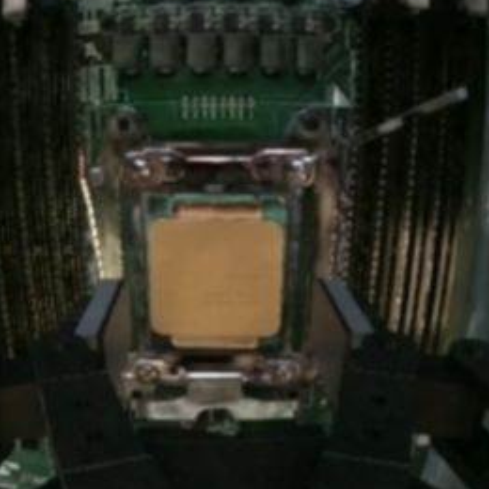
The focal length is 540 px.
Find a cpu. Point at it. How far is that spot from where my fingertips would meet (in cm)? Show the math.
Where the fingertips would meet: at (220, 314), depth ≈ 15.1 cm
Cpu: at (232, 243), depth ≈ 16.9 cm
Ahead = object depth − fingertip depth = 16.9 − 15.1 = 1.8 cm
Right of the fingertips ≈ 0.4 cm
Down from the fingertips ≈ -1.9 cm
Total distance = √(ahead² + right² + down²) = √(1.8² + 0.4² + (-1.9)²) = 2.6 cm
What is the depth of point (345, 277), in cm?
17.9
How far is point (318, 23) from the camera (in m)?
0.159
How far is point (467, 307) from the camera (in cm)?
17.8
